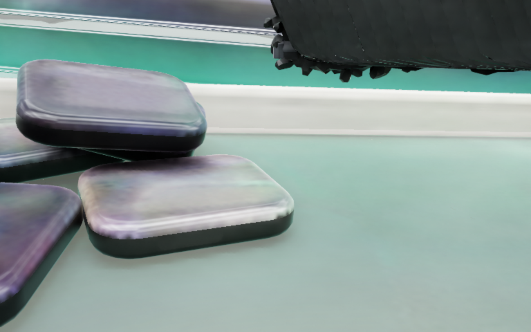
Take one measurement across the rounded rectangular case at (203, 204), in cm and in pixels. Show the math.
Actual size ≈ 4.5 cm
Endpoints: (83, 214), (291, 197)
Size in pixels = sqrt((291 - 83)^2 + (214 - 197)^2) = 209 px
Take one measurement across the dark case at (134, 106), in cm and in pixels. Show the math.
Actual size ≈ 4.4 cm
Endpoints: (16, 101), (201, 110)
Size in pixels = sqrt((201 - 16)^2 + (110 - 101)^2) = 185 px
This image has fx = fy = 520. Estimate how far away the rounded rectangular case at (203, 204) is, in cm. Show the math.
Distance = focal length * actual size / size in pixels = 520 * 4.5 / 209 = 11.2 cm
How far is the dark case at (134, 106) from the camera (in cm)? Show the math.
Distance = focal length * actual size / size in pixels = 520 * 4.4 / 185 = 12.4 cm
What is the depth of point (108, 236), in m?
0.101
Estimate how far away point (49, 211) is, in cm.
10.4
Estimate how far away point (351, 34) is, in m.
0.065
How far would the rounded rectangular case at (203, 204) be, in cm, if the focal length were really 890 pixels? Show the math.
Distance = focal length * actual size / size in pixels = 890 * 4.5 / 209 = 19.2 cm
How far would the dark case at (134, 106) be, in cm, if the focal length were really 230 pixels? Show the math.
Distance = focal length * actual size / size in pixels = 230 * 4.4 / 185 = 5.5 cm
